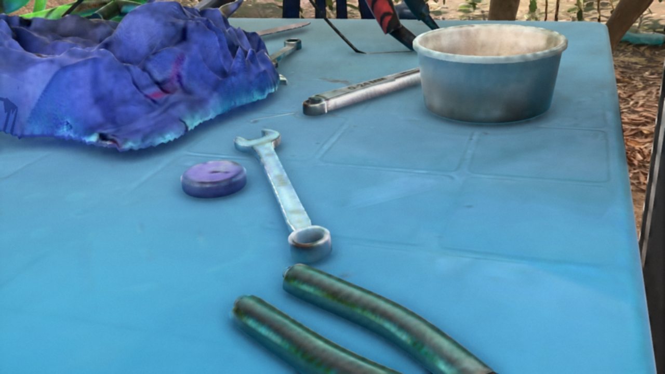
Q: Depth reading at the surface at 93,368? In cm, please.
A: 26.7
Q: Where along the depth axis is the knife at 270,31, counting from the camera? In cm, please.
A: 79.8
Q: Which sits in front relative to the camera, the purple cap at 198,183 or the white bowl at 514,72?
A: purple cap
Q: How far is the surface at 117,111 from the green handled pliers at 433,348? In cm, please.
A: 31.7
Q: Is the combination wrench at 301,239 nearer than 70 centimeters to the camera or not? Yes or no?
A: Yes
